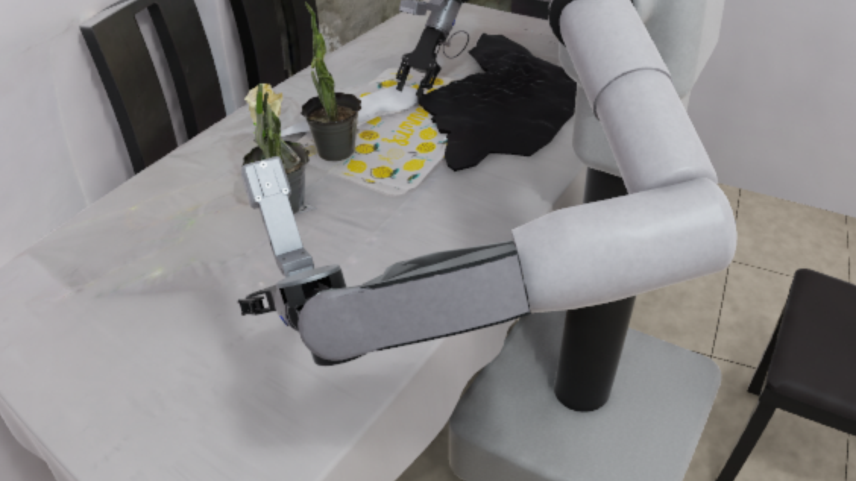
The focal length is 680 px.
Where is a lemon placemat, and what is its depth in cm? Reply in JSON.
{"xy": [383, 157], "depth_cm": 132.6}
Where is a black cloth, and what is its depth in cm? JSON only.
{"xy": [489, 108], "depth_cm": 143.5}
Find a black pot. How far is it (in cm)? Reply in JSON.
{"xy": [330, 147], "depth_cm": 129.5}
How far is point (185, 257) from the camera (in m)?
1.105
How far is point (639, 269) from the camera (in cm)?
53.2
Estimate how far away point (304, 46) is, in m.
1.867
